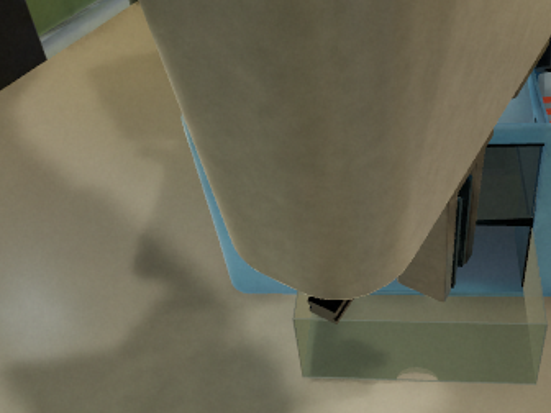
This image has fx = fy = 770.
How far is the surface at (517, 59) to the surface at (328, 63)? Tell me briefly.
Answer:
Roughly 87 mm in a straight line.
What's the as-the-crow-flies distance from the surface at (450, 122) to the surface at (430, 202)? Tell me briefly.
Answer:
19 mm
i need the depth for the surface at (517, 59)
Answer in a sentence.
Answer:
Its depth is about 177 mm.
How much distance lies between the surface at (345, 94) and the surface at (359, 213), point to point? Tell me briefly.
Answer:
Straight line: 31 mm.
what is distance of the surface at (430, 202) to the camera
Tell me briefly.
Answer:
Somewhere near 159 mm.
